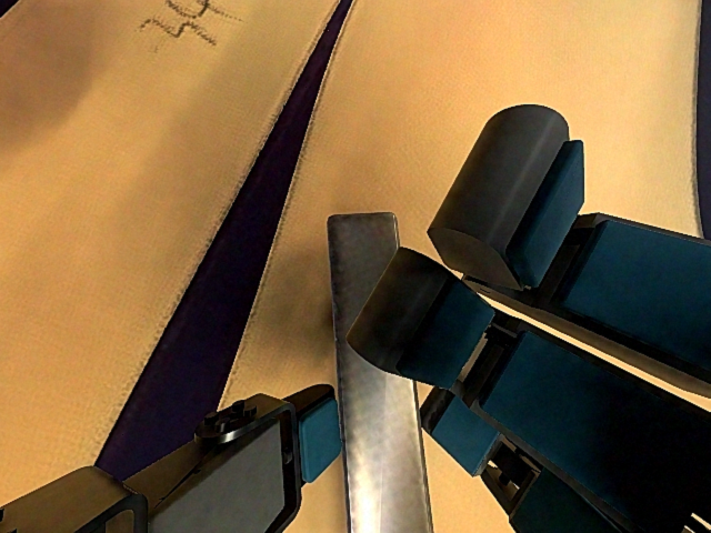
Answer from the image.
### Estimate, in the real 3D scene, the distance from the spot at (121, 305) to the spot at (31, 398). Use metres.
0.065 m

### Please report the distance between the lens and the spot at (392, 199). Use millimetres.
152 mm

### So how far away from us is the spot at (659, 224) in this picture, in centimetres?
16.2 cm

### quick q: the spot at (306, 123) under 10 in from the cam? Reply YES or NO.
YES

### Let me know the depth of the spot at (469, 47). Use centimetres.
17.4 cm

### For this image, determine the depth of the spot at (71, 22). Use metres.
0.157 m

